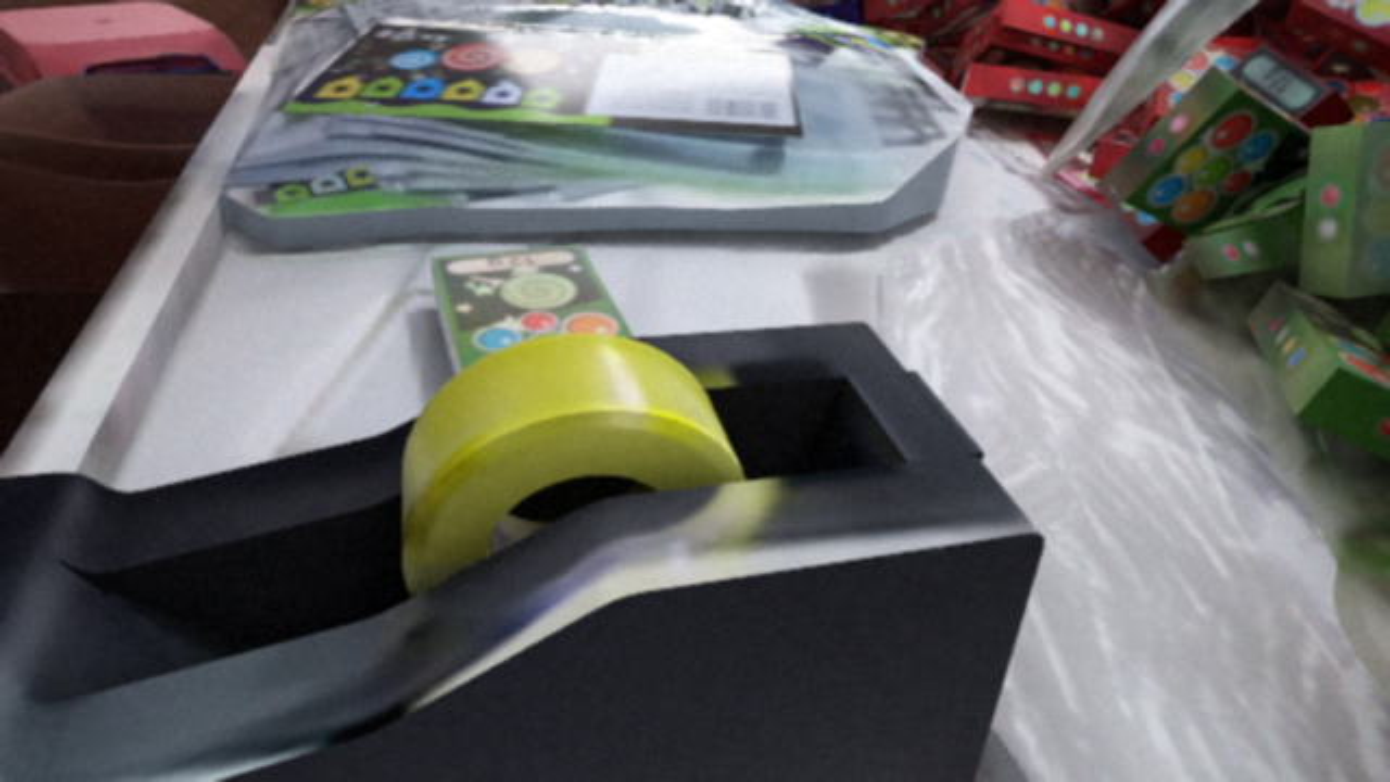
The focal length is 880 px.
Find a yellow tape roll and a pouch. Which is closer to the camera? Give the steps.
Yellow tape roll: pixel (567, 407), depth ≈ 10.5 cm
Pouch: pixel (526, 81), depth ≈ 35.2 cm
Comparison: 10.5 < 35.2
Closer to the camera: yellow tape roll
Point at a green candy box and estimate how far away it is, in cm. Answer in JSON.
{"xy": [1226, 179], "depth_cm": 30.0}
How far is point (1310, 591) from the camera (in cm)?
19.8
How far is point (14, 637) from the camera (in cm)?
10.8
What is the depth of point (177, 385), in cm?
23.2
